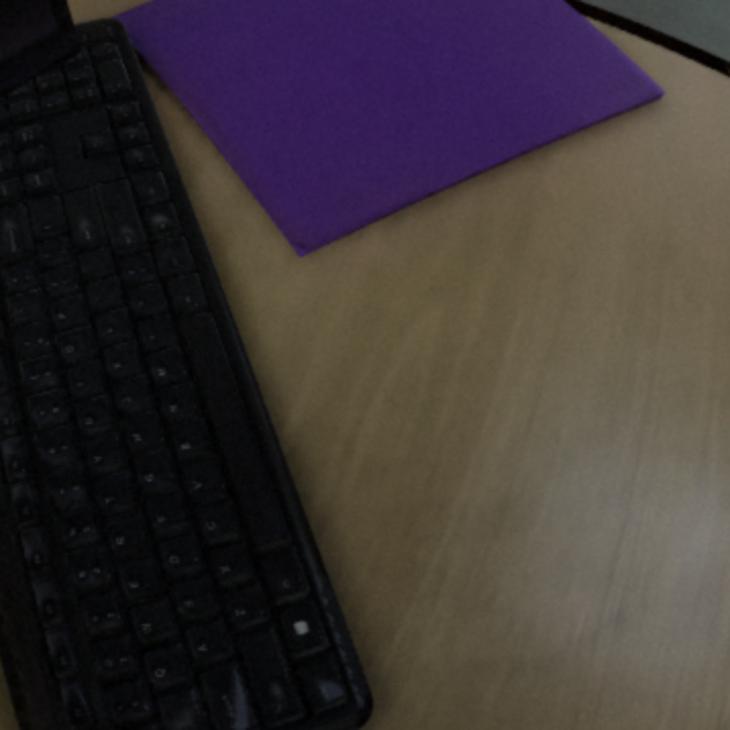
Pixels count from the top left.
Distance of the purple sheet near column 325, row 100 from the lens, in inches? 17.4 inches.
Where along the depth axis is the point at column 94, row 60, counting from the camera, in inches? 16.8 inches.
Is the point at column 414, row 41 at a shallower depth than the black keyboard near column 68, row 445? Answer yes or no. No.
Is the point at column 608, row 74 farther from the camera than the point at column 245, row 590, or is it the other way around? The point at column 608, row 74.
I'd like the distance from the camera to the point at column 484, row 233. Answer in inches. 16.3 inches.
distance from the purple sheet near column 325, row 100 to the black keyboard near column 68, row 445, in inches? 10.1 inches.
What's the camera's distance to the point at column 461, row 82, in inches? 18.1 inches.
